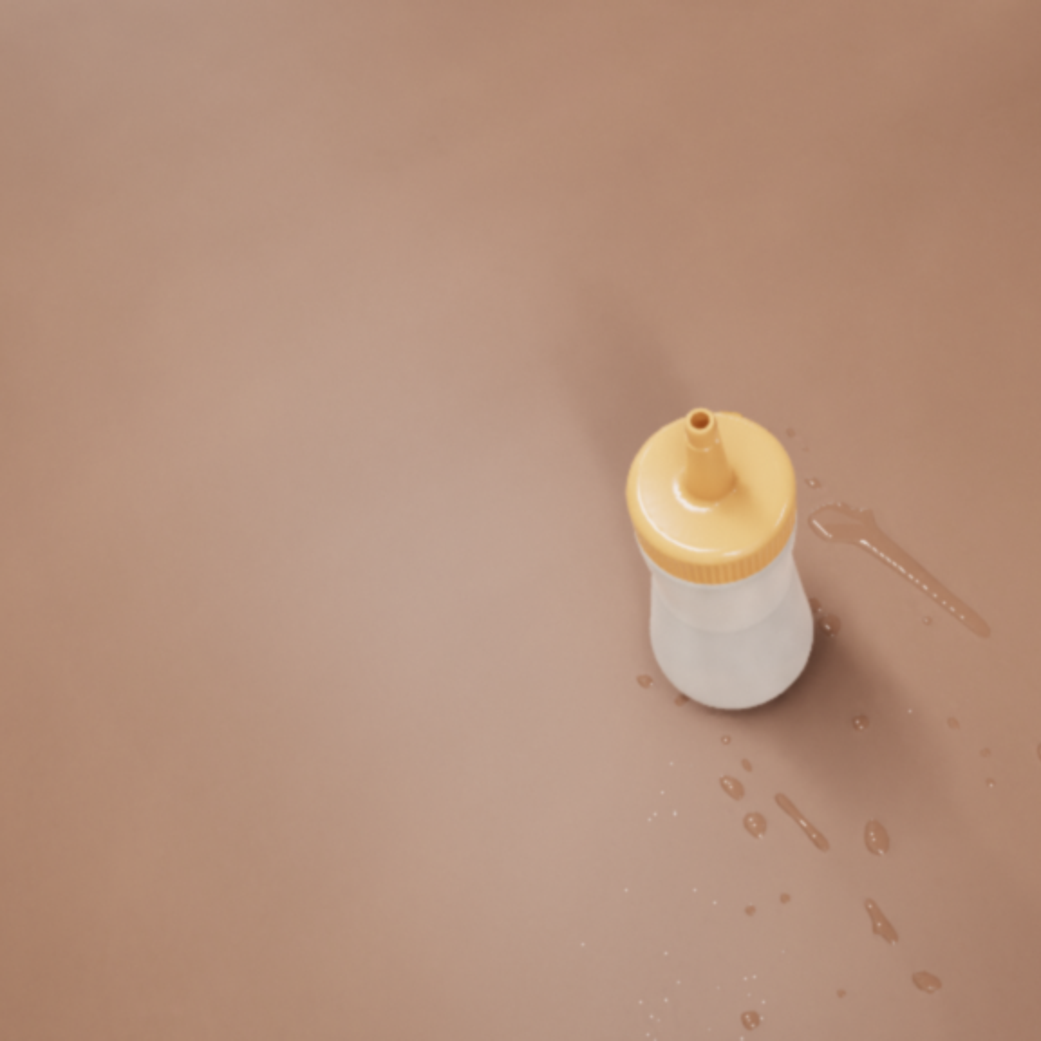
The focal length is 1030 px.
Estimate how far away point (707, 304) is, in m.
0.533
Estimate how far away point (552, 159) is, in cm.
58.9
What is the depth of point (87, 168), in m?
0.647
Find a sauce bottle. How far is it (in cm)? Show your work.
Position in the image: (711, 658)
Edge pixels: (650, 629), (809, 605)
Span in the image = sqrt((809 - 650)^2 + (629 - 605)^2) = 161 px
Physical span ≈ 6.5 cm
Depth = focal length * physical span / span in the image = 1030 * 6.5 / 161 = 41.6 cm
